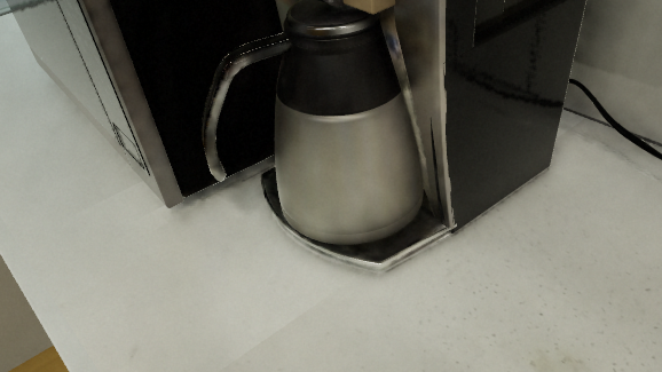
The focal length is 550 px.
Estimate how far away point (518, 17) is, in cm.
44.0
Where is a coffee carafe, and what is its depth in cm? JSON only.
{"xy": [360, 149], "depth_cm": 46.7}
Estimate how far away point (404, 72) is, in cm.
44.0
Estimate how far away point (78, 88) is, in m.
0.668
